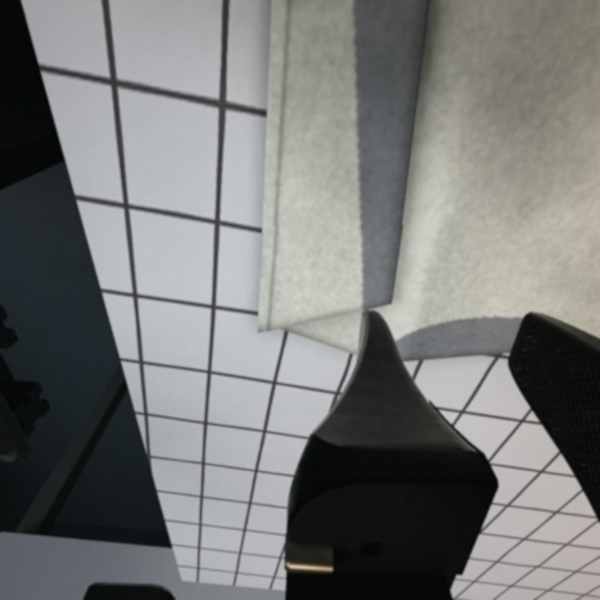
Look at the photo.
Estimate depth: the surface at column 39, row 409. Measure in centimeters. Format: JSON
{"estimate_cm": 28.5}
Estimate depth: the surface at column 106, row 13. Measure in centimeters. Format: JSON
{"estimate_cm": 12.6}
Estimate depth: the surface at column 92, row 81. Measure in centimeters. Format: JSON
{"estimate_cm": 13.8}
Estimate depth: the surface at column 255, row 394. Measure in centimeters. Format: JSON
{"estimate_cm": 23.2}
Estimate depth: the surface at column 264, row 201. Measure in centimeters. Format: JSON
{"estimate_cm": 15.4}
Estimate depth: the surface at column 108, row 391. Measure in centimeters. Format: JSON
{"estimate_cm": 62.9}
